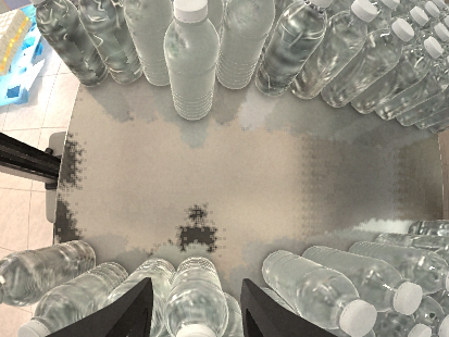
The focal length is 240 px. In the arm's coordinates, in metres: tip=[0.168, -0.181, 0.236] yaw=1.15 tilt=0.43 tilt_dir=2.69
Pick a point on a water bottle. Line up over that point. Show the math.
Water bottle: pixel (250, 24)
Spot straight below the gripper: (197, 238)
Gap right in the image: about 0.051 m
Gap up in the image: about 0.233 m
Image right, in the arm's axes = (cos(yaw), sin(yaw)) = (cos(1.15), sin(1.15)) = (0.408, 0.913)
Image up, in the arm's axes = (-sin(yaw), cos(yaw)) = (-0.913, 0.408)
Move = gap right * image right + gap up * image up = 0.051 * (0.408, 0.913) + 0.233 * (-0.913, 0.408) = (-0.192, 0.142) m
Goal = tip + move = (0.168, -0.181) + (-0.192, 0.142) = (-0.024, -0.039) m
Length of the move = sqrt((-0.192)^2 + 0.142^2) = 0.239 m
Lined up before the move (within 0.02 m)? 0.239 >= 0.02, so no
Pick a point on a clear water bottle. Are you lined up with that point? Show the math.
Clear water bottle: pixel (306, 30)
Spot straight below the gripper: (197, 238)
Gap right in the image: about 0.112 m
Gap up in the image: about 0.228 m
Image right, in the arm's axes = (cos(yaw), sin(yaw)) = (cos(1.15), sin(1.15)) = (0.408, 0.913)
Image up, in the arm's axes = (-sin(yaw), cos(yaw)) = (-0.913, 0.408)
Move = gap right * image right + gap up * image up = 0.112 * (0.408, 0.913) + 0.228 * (-0.913, 0.408) = (-0.162, 0.195) m
Goal = tip + move = (0.168, -0.181) + (-0.162, 0.195) = (0.006, 0.014) m
Length of the move = sqrt((-0.162)^2 + 0.195^2) = 0.254 m
Lined up (within 0.02 m)? 0.254 >= 0.02, so no
